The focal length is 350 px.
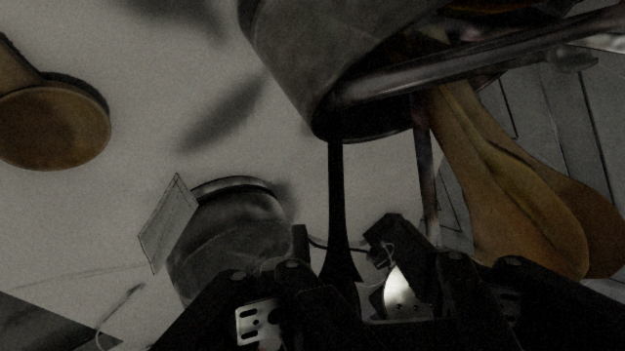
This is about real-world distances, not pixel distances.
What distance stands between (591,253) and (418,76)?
0.576 ft

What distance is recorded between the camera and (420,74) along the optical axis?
20.3 centimetres

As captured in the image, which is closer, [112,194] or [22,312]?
[112,194]

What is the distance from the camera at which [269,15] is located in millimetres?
237

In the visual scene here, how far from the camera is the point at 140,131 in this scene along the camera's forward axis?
30.9 centimetres

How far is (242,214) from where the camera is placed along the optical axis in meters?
0.379

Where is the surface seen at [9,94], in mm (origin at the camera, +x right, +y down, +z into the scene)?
(-190, -51, 222)

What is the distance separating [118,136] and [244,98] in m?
0.115

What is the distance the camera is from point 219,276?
114 millimetres

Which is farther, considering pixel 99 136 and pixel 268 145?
pixel 268 145

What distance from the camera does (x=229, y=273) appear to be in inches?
4.56

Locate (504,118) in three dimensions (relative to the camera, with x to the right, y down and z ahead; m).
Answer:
(0.277, -0.083, 0.512)

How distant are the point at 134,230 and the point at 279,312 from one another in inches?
13.16

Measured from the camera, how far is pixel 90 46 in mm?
244

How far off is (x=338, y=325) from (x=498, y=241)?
211mm

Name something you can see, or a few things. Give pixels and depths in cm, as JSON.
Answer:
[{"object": "translucent grey sheet", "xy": [164, 234], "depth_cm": 37.3}]

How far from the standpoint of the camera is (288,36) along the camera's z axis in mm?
219

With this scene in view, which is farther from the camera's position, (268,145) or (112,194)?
(268,145)
